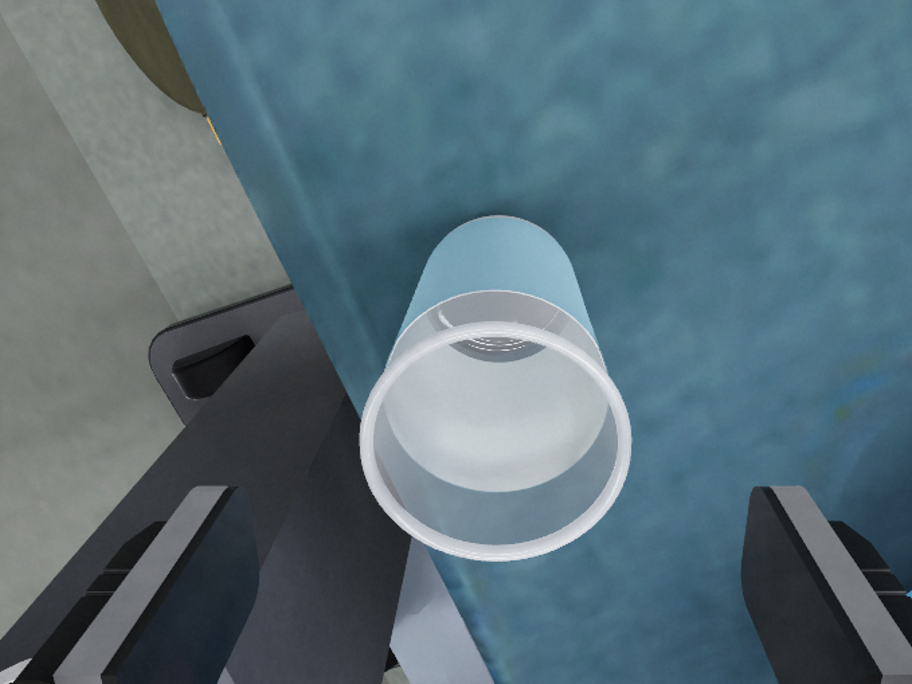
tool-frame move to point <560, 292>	1 inch to the right, 1 inch up, 2 inches forward.
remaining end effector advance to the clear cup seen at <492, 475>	2 inches.
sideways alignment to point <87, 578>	9 inches to the left.
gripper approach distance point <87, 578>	8 inches.
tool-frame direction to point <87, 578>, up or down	In the tool frame, pointing straight at point <87, 578> requires the gripper to move down.
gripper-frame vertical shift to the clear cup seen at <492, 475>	The TCP, moving up or down in the gripper frame to center on the clear cup seen at <492, 475>, needs to go 1 inch down.
